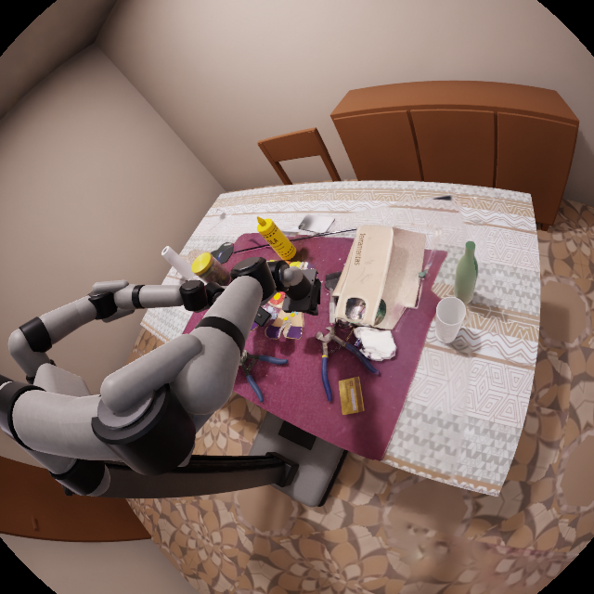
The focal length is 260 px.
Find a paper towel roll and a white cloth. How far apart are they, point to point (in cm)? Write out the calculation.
Paper towel roll: pixel (176, 262), depth ≈ 106.2 cm
White cloth: pixel (378, 344), depth ≈ 59.8 cm
Offset in the image plane ≈ 76.6 cm
Depth offset = 106.2 − 59.8 = 46.4 cm
Straight-line distance = √(offset in the image plane² + depth offset²) = √(76.6² + 46.4²) = 89.6 cm
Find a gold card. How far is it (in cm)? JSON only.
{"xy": [353, 402], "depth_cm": 58.3}
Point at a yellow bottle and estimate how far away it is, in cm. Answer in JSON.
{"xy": [290, 250], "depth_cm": 87.9}
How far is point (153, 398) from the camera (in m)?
0.18
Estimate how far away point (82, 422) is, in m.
0.16
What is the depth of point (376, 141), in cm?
131.0
